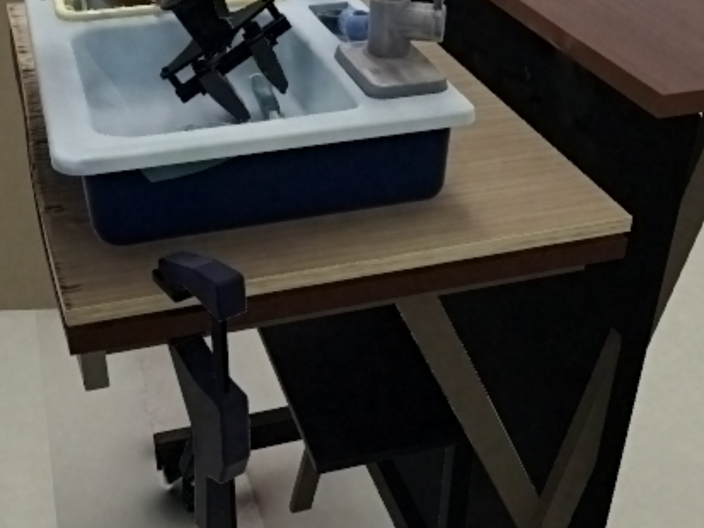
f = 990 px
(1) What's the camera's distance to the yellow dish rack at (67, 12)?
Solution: 756 millimeters
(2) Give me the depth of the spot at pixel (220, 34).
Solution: 712 millimeters
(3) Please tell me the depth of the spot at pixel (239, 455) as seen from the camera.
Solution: 623 millimeters
